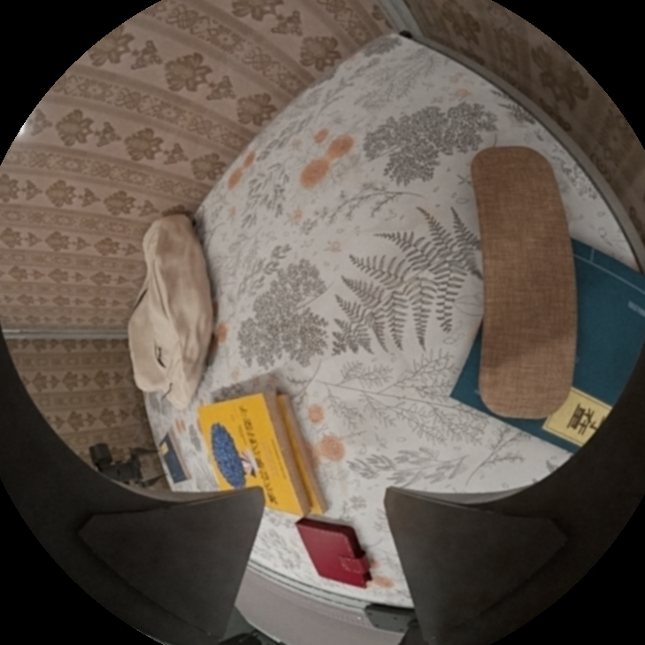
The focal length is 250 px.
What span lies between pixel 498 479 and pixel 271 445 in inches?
8.36

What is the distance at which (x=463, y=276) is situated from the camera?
0.509ft

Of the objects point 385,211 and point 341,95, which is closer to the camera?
point 385,211

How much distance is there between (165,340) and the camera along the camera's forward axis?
37.6 centimetres

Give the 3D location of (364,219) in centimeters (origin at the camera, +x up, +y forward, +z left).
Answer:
(8.9, 20.3, -3.7)

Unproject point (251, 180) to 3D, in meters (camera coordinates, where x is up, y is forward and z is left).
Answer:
(0.204, 0.307, 0.102)

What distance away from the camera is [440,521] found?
42 millimetres

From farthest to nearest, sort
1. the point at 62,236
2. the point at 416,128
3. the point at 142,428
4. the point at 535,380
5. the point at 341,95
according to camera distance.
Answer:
the point at 142,428 > the point at 62,236 > the point at 341,95 > the point at 416,128 > the point at 535,380

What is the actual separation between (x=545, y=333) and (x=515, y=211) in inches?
2.79

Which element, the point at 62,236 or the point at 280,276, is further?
the point at 62,236

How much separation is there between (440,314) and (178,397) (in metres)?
0.455

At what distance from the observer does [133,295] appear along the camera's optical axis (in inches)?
24.88

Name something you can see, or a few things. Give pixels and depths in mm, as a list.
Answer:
- beige bag (169, 248): 355 mm
- brown elongated case (530, 310): 101 mm
- small red case (331, 545): 201 mm
- yellow book (242, 455): 265 mm

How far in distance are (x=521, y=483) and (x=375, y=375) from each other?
15.5 cm

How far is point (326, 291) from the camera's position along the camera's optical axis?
227mm

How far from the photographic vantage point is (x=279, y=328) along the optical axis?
264 millimetres

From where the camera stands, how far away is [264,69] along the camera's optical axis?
0.735 feet

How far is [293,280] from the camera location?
0.828ft
